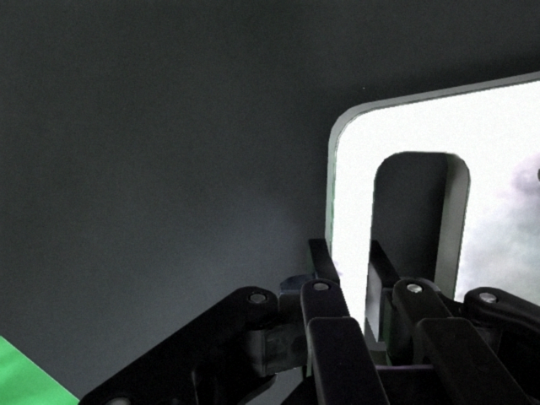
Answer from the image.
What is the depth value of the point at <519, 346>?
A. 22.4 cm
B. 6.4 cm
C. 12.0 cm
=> C
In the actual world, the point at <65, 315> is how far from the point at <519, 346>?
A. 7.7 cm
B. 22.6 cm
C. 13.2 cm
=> B
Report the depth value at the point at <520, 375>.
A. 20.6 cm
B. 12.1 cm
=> B
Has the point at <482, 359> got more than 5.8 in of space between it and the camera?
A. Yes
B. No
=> B
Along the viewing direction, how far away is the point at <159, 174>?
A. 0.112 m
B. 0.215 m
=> B
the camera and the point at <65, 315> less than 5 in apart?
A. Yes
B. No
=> B
